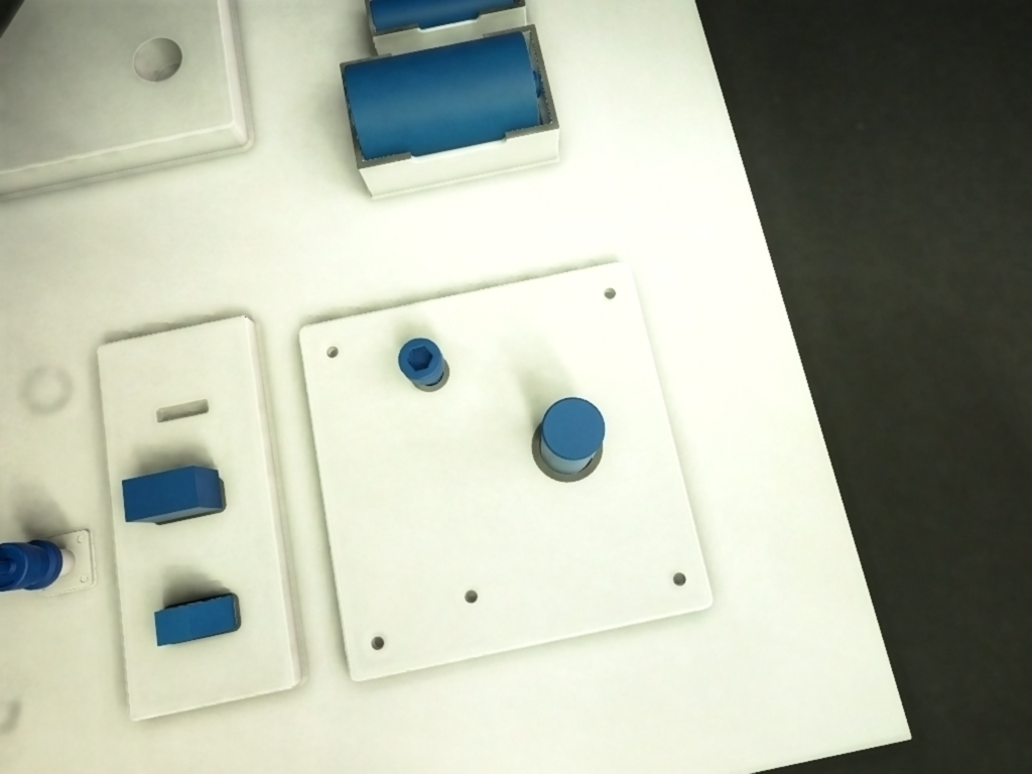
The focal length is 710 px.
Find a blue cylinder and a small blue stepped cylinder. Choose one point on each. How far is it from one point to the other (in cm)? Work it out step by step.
Blue cylinder: pixel (566, 424), depth ≈ 17.9 cm
Small blue stepped cylinder: pixel (27, 565), depth ≈ 19.9 cm
Difference in the image plane ≈ 15.5 cm
Depth difference = 19.9 - 17.9 = 2.0 cm
Straight-line distance = √(difference in the image plane² + depth difference²) = √(15.5² + 2.0²) = 15.6 cm
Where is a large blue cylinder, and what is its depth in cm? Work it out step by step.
Position in the image: (394, 96)
Edge pixels: (351, 116), (539, 79)
Apparent span = √((539 - 351)² + (116 - 79)²) = 192 px
Physical span ≈ 5.9 cm
Distance = focal length × physical span / apparent span = 710 × 5.9 / 192 = 21.8 cm
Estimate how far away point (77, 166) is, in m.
0.24
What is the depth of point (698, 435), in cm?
22.6
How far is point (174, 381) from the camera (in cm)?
22.6
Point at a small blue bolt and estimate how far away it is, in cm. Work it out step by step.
Position in the image: (414, 361)
Edge pixels: (407, 377), (438, 346)
Apparent span = √((438 - 407)² + (377 - 346)²) = 44 px
Physical span ≈ 1.3 cm
Distance = focal length × physical span / apparent span = 710 × 1.3 / 44 = 21.0 cm
